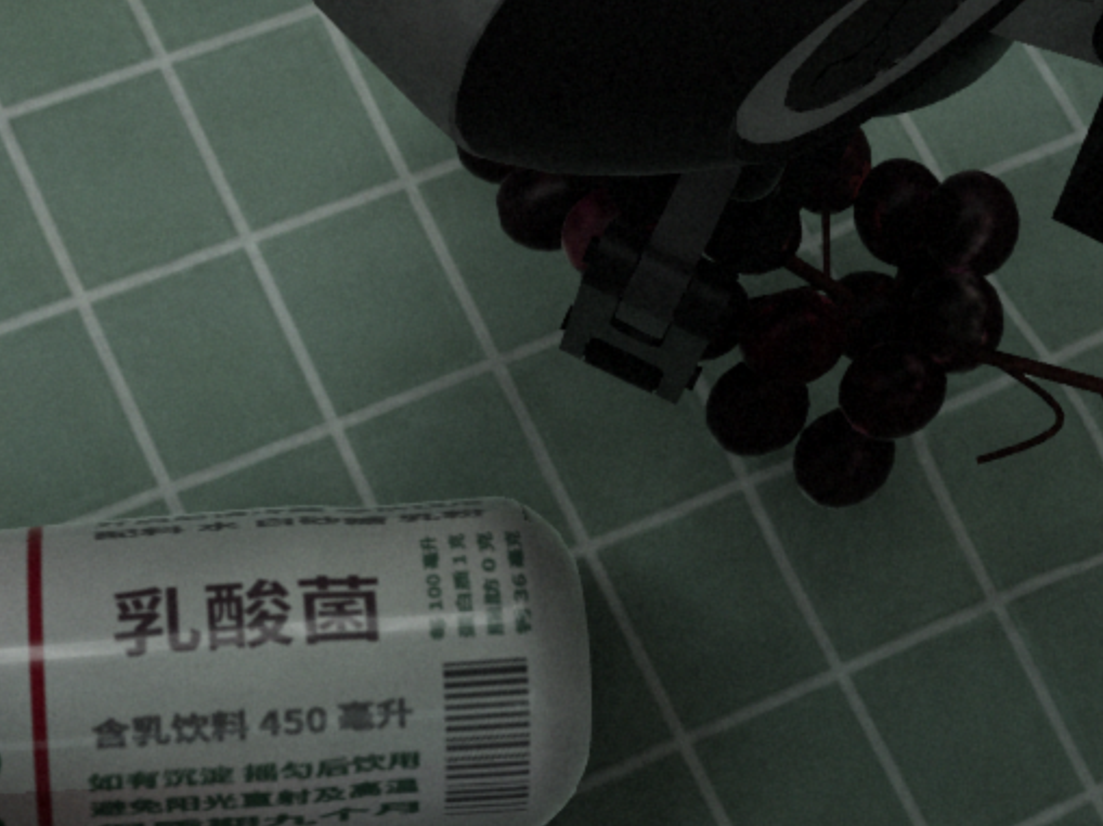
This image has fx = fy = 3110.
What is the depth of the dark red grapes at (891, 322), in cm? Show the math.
Physical size ≈ 7.1 cm
Endpoints: (708, 434), (1013, 249)
Size in the image = √((1013 − 708)² + (434 − 249)²) = 357 px
Depth = focal length × physical size ÷ size in the image = 3110 × 7.1 ÷ 357 = 61.9 cm
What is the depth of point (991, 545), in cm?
69.9
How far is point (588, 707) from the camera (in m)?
0.612
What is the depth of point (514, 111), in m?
0.345
